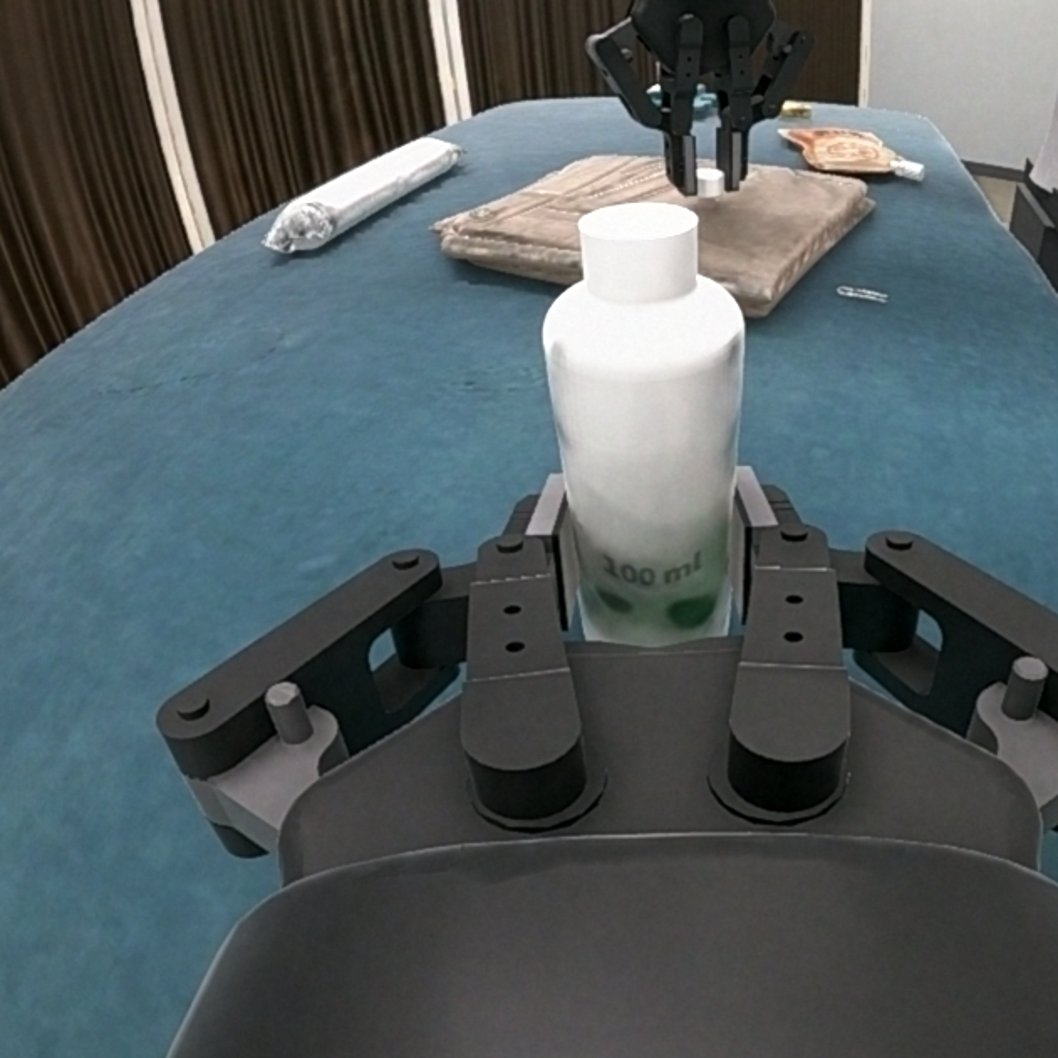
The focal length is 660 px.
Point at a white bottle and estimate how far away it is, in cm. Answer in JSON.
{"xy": [653, 403], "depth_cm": 10.8}
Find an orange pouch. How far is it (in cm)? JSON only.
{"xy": [840, 143], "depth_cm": 56.4}
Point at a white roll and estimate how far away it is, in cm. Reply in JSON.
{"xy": [421, 158], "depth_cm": 56.1}
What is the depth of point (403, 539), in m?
0.212
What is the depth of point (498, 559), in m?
0.112
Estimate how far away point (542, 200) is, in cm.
42.7
